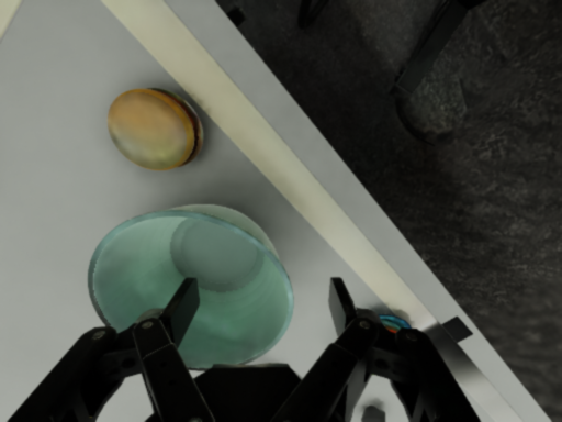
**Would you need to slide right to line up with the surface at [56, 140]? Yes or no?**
No

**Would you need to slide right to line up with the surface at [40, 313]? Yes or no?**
No

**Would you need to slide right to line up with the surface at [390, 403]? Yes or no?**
Yes

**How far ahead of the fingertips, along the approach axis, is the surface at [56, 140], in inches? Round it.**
3 in ahead.

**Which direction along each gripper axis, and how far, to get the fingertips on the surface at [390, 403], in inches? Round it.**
It's 7 in to the right, 12 in down and 5 in forward in the gripper's frame.

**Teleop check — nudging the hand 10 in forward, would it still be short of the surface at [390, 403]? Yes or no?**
No

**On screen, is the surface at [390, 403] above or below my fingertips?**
The surface at [390, 403] appears below the fingertips in the picture.

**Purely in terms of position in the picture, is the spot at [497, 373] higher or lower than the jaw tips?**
In the picture, the spot at [497, 373] appears lower than the jaw tips.

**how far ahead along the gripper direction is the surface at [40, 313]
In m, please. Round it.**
Something like 0.10 m.

